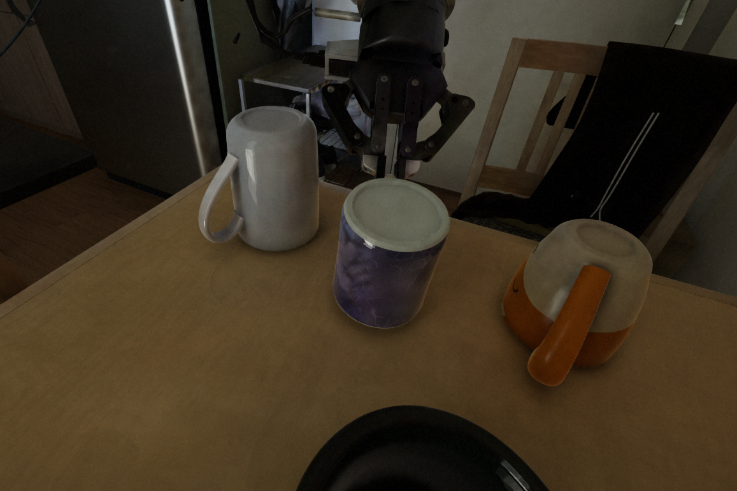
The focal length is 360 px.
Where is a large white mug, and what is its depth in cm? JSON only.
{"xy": [274, 137], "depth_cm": 30.1}
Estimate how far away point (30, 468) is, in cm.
21.1
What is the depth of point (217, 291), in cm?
32.3
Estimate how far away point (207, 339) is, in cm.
28.4
